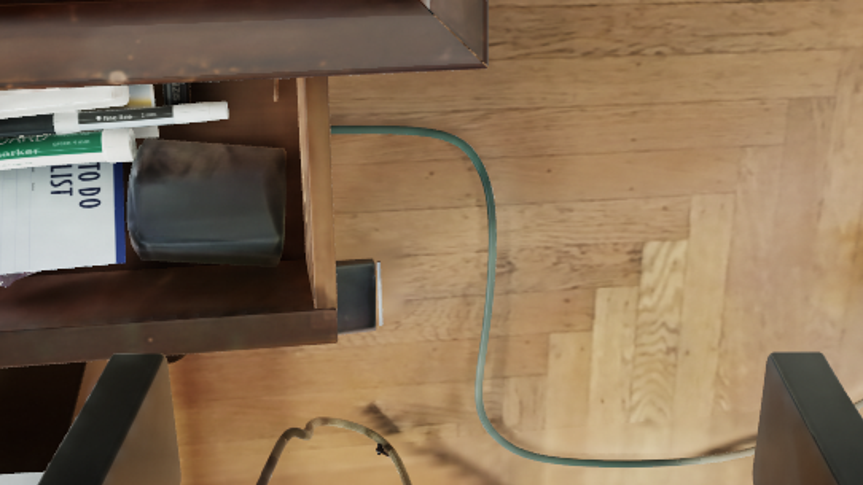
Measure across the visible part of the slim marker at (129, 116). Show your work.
True size ≈ 8.9 cm
Endpoints: (54, 123), (227, 108)
Size in the image = √((227 − 54)² + (123 − 108)²) = 174 px
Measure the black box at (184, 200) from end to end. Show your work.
True size ≈ 8.2 cm
Endpoints: (127, 198), (284, 206)
Size in the image = √((284 − 127)² + (206 − 198)²) = 157 px
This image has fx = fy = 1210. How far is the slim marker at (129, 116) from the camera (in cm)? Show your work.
Depth = focal length × true size / size in the image = 1210 × 8.9 / 174 = 61.9 cm
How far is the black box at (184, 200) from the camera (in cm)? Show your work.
Depth = focal length × true size / size in the image = 1210 × 8.2 / 157 = 63.2 cm
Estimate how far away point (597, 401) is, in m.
1.41
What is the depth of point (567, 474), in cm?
143.9
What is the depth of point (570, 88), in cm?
125.7
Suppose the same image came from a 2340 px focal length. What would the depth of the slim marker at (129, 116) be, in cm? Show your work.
Depth = focal length × true size / size in the image = 2340 × 8.9 / 174 = 119.7 cm
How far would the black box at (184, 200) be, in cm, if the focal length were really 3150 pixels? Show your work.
Depth = focal length × true size / size in the image = 3150 × 8.2 / 157 = 164.5 cm
